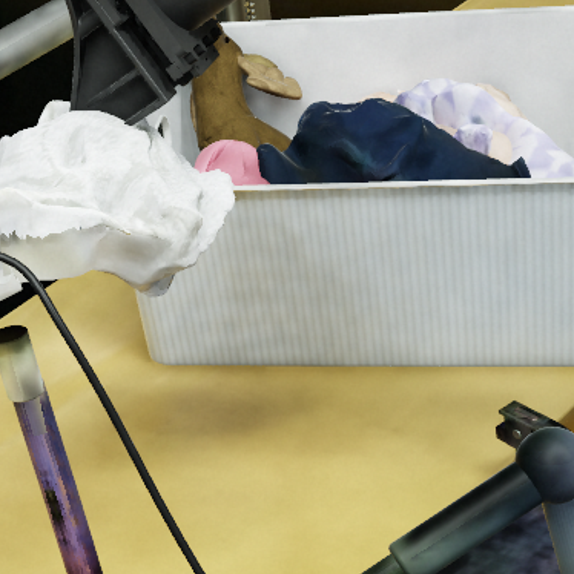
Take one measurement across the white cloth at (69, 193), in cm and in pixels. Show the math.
Physical size: about 10.0 cm
Edge pixels: (53, 279), (85, 110)
Size in the image = sqrt((85 - 53)^2 + (279 - 110)^2) = 172 px
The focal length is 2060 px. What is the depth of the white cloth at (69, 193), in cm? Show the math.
Distance = focal length * physical size / size in the image = 2060 * 10.0 / 172 = 119.8 cm
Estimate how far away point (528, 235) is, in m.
1.439
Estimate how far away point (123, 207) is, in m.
1.150
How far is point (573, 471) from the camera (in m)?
0.994
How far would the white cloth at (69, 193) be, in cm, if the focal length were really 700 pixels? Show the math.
Distance = focal length * physical size / size in the image = 700 * 10.0 / 172 = 40.7 cm
